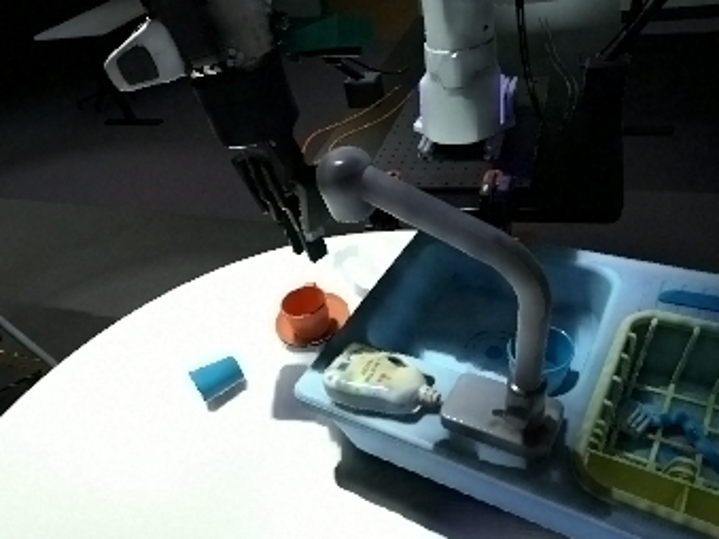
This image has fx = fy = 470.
How far off is the blue toy sink at (x=435, y=340) from whoever took this picture?
(1) 239 mm
(2) 2149 mm
(3) 1034 mm
(4) 497 mm
Answer: 4
The grey toy faucet at (x=484, y=416) or the blue strip at (x=715, y=300), farther from camera?
(1) the blue strip
(2) the grey toy faucet
Answer: 1
How much further from the camera does the spot at pixel (x=268, y=391) appear to be than the spot at pixel (x=440, y=478)?
(1) 157 mm
(2) 278 mm
(3) 491 mm
(4) 89 mm
Answer: 1
